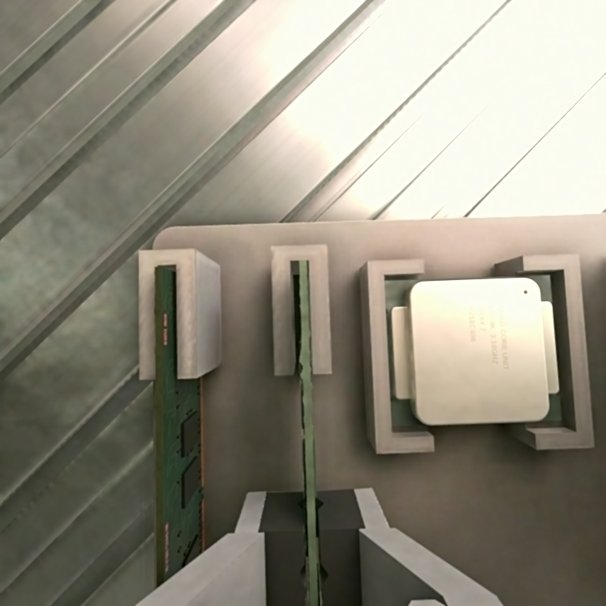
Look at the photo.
Let me know the depth of the silver cpu at <471, 328>. [centimeters] Answer in a sentence.
Answer:
I'd estimate 8.7 centimeters.
Between the silver cpu at <471, 328> and the green ram stick at <308, 506>, what's the distance, in centimeters? Tell me briefly.
Answer:
Just about 6.5 centimeters.
distance from camera to the green ram stick at <308, 506>, in centimeters? Tell me briefly.
Answer:
6.1 centimeters from the camera.
Of the spot at pixel <304, 382> and the spot at pixel <423, 123>, which has the smaller depth? Tell me briefly.
Answer:
Should be the spot at pixel <304, 382>.
